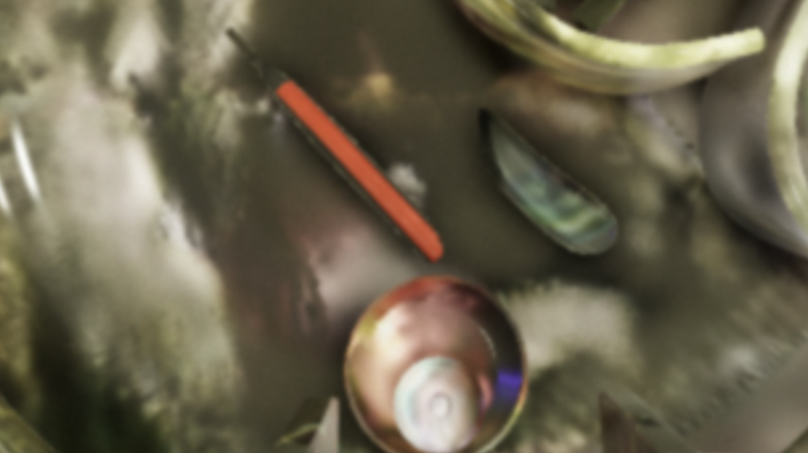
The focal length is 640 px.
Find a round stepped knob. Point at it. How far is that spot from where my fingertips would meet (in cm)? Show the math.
Where the fingertips would meet: at (472, 438), depth ~ 13.2 cm
Round stepped knob: at (422, 345), depth ~ 16.0 cm
Ahead = object depth - fingertip depth = 16.0 - 13.2 = 2.8 cm
Right of the fingertips ~ -1.1 cm
Down from the fingertips ~ -1.1 cm
Total distance = sqrt(ahead**2 + right**2 + down**2) = sqrt(2.8**2 + (-1.1)**2 + (-1.1)**2) = 3.2 cm
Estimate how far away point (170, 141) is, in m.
0.187
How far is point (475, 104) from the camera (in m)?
0.189
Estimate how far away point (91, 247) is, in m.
0.177
